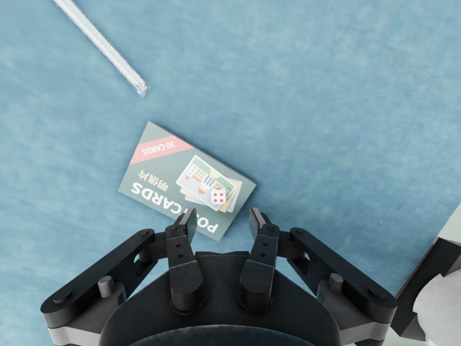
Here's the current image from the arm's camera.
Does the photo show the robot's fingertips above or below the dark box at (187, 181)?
below

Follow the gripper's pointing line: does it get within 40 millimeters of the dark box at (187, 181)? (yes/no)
no

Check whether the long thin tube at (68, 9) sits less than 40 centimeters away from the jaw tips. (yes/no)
yes

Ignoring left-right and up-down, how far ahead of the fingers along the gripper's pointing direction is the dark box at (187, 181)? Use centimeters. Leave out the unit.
4.3

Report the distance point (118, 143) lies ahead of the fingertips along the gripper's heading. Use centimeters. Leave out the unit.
6.1

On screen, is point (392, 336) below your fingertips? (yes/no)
yes

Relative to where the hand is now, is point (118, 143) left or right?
left

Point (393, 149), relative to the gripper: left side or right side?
right

